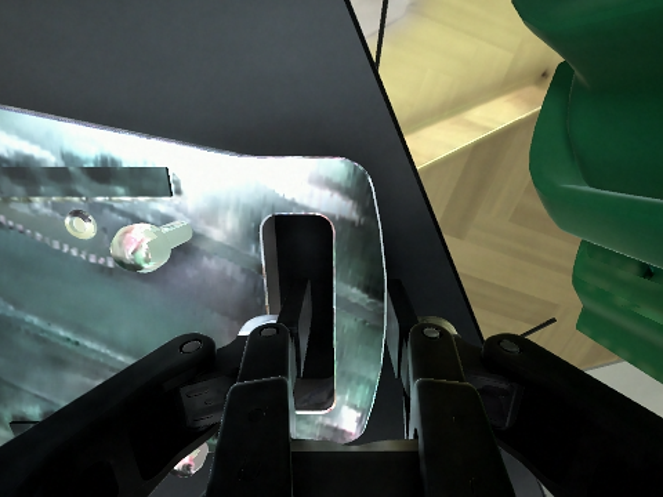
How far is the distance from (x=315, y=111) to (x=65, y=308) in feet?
0.407

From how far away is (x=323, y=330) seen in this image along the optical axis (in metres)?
0.135

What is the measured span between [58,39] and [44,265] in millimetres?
82

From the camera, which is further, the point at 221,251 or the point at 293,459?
the point at 221,251

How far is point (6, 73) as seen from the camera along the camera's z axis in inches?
4.26

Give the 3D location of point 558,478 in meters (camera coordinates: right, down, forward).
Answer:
(0.051, 0.052, 0.061)

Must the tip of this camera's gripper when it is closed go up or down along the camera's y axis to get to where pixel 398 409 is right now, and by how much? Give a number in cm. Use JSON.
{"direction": "down", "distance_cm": 6.4}

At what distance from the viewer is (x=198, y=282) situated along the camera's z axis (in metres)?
0.107

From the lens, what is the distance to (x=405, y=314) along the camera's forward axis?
0.300 ft

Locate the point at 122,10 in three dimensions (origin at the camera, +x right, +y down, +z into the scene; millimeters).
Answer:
(-73, -83, 100)

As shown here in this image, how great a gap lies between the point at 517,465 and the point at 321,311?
149mm

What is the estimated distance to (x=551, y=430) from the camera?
6.7cm

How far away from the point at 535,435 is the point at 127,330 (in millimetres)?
142

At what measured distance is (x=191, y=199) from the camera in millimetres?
98

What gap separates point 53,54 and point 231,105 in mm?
65

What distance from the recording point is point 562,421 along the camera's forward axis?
0.210 ft

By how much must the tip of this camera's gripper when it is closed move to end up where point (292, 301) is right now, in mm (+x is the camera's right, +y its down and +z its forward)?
(-21, -3, -24)

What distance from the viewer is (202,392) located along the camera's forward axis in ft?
0.234

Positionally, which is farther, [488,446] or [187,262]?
[187,262]

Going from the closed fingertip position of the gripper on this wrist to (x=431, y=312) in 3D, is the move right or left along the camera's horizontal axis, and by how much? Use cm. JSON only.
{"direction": "right", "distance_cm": 4.0}

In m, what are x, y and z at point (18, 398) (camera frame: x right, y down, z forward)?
(-0.137, 0.066, 0.128)

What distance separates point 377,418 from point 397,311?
92 mm

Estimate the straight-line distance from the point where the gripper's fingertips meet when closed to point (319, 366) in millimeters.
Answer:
44

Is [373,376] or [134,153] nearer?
[134,153]

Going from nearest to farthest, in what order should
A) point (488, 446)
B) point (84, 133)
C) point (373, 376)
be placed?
point (488, 446), point (84, 133), point (373, 376)

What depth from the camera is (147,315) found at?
0.113m

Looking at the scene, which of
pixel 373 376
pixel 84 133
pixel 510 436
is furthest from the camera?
pixel 373 376
